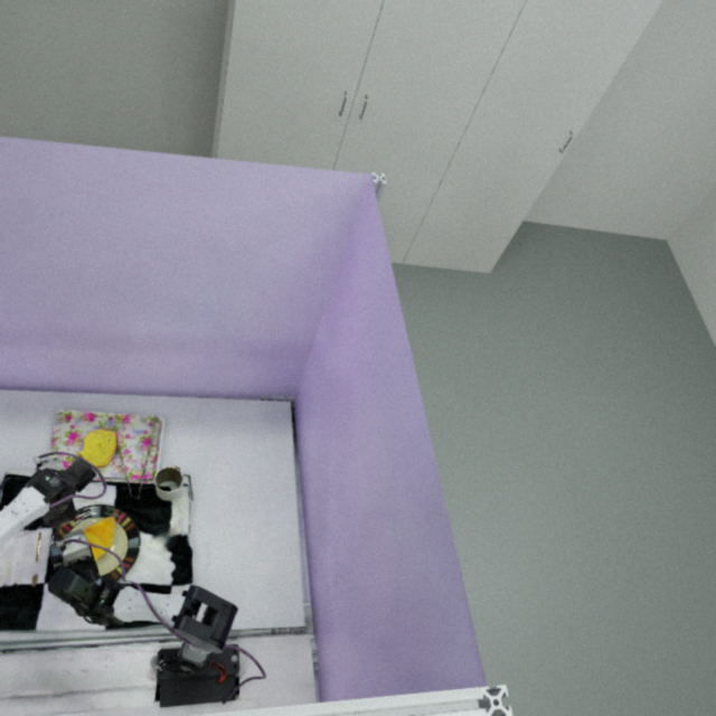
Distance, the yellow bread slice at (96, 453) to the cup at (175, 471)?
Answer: 0.8 ft.
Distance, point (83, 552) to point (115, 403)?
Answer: 2.0 ft.
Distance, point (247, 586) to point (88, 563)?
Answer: 1.5 ft.
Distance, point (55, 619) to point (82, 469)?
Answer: 1.4 ft.
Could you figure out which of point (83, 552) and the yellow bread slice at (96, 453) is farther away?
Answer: The yellow bread slice at (96, 453).
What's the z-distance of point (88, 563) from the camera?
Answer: 5.2 ft.
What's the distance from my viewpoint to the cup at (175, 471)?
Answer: 6.3 ft.
